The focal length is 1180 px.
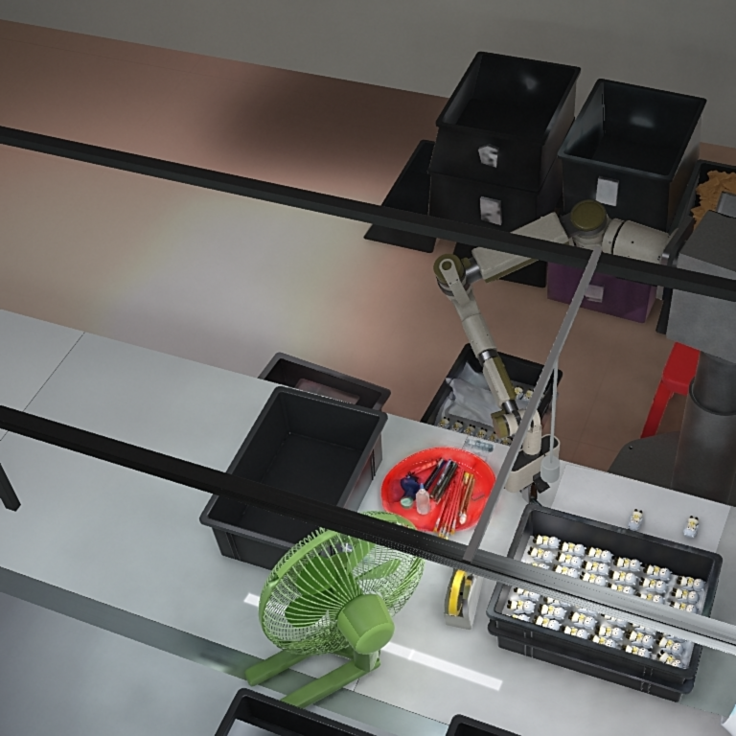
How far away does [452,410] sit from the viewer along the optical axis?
3486mm

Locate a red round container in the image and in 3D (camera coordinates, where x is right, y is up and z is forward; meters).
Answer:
[481, 471], at (0.290, -0.266, 3.026)

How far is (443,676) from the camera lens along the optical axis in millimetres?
2663

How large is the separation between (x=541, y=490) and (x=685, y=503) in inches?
15.48

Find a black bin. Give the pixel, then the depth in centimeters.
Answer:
(497,147), 417.0 centimeters

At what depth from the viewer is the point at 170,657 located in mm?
2749

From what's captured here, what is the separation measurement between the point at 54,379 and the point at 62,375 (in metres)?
0.028

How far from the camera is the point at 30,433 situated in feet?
6.598

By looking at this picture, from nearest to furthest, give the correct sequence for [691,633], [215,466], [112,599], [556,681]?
[691,633], [556,681], [112,599], [215,466]

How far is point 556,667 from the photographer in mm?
2655

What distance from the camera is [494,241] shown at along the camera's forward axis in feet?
7.321

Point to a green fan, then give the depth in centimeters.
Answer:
(372, 622), 244.1 centimeters

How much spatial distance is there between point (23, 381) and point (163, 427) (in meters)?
0.473

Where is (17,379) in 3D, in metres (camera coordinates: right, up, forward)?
(-1.004, -0.034, 3.392)

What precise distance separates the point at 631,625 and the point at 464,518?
50.4 cm

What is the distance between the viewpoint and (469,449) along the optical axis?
309.1 cm

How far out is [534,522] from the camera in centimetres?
276.8

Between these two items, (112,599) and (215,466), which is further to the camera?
(215,466)

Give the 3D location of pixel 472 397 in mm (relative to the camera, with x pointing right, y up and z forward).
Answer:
(312, -87, 3514)

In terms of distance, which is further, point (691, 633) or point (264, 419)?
point (264, 419)
